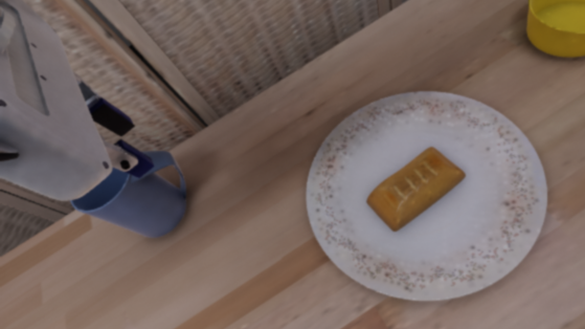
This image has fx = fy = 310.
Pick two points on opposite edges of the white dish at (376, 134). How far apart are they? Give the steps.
Physical size ≈ 25.2 cm
Edges: (306, 195), (547, 195)
Apparent size = 547 - 306 = 241 px
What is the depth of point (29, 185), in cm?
18.0
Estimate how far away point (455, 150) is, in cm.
36.8
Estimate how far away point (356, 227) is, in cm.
35.5
